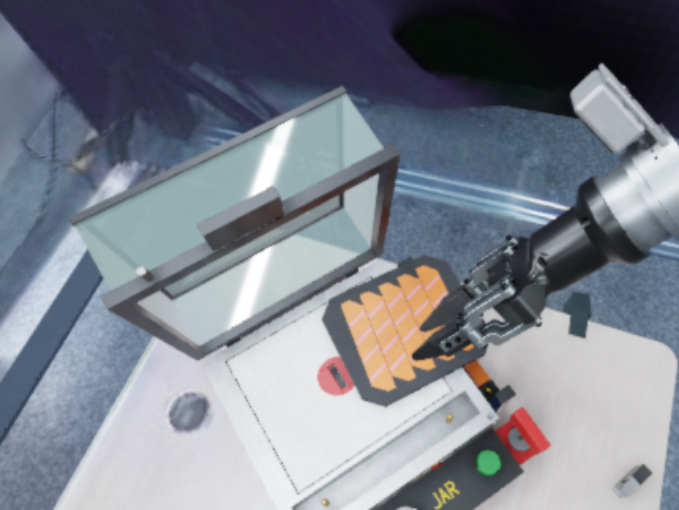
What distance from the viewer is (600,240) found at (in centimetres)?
34.3

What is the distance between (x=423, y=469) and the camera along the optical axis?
18.61 inches

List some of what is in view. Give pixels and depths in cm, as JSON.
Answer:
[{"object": "red switch", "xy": [526, 428], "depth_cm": 48.1}, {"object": "sealer", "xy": [258, 218], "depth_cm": 35.1}]

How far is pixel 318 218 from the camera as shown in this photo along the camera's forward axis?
57.9cm

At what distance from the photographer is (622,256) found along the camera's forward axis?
0.34 meters

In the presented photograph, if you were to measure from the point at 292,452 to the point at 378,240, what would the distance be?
216mm

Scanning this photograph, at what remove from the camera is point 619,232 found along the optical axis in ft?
1.09

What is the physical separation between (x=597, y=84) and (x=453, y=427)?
33.9 cm

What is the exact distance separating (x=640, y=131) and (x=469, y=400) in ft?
0.97

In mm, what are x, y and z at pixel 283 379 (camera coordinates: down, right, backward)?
(124, -54, -529)

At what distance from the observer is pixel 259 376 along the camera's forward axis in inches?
20.99

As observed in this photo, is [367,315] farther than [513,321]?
Yes

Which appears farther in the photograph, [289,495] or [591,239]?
[289,495]

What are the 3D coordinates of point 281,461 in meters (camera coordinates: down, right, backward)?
(0.193, -0.053, -0.491)

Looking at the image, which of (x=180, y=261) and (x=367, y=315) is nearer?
(x=180, y=261)

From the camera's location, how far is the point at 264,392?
525mm

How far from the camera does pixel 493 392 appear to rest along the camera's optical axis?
0.54 metres

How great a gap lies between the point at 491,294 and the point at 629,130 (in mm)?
143
